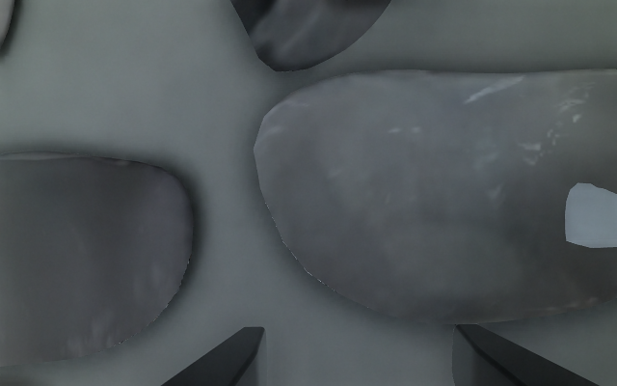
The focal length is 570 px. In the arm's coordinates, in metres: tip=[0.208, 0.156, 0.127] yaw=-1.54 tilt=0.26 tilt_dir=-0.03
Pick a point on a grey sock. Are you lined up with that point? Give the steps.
Grey sock: pixel (401, 216)
Going straight down, the gripper lands at: (346, 313)
Gap right in the picture ≈ 0.014 m
Gap up in the picture ≈ 0.025 m
Picture right, in the arm's axes = (cos(yaw), sin(yaw)) = (cos(-1.54), sin(-1.54)) = (0.031, -1.000)
Picture up, in the arm's axes = (-sin(yaw), cos(yaw)) = (1.000, 0.031)
Move = gap right × picture right + gap up × picture up = 0.014 × (0.031, -1.000) + 0.025 × (1.000, 0.031) = (0.025, -0.013) m
Goal = tip + move = (0.208, 0.156) + (0.025, -0.013) = (0.233, 0.143) m
Length of the move = √(0.025² + (-0.013)²) = 0.028 m
Lined up (within 0.02 m)? 0.028 ≥ 0.02, so no
